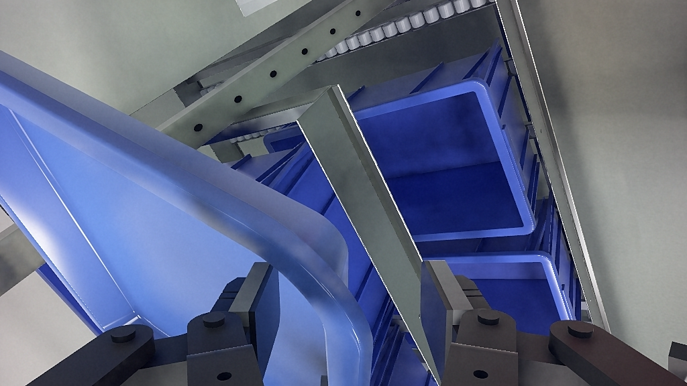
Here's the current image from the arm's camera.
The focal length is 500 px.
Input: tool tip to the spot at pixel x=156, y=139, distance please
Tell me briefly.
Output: About 8.3 cm.
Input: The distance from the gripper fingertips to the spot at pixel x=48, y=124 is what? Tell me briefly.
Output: Around 10.7 cm, I'd say.
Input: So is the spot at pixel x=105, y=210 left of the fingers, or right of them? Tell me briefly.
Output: The spot at pixel x=105, y=210? left.
